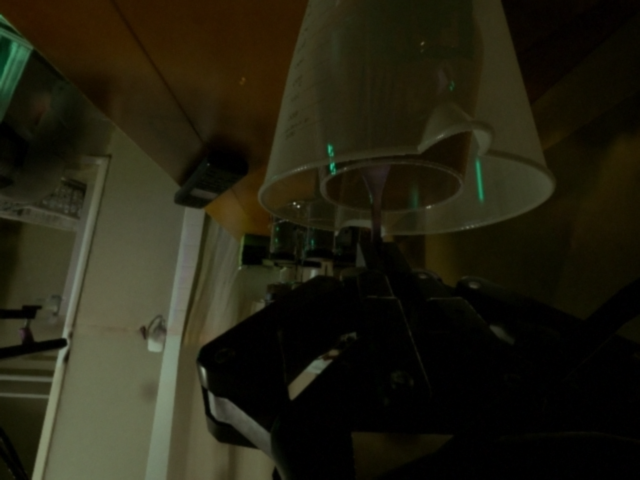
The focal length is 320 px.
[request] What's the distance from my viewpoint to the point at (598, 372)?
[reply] ~3.2 inches
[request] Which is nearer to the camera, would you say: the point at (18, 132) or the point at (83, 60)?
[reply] the point at (83, 60)
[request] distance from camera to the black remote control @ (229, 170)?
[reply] ~14.8 inches
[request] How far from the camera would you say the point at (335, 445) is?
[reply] ~2.5 inches
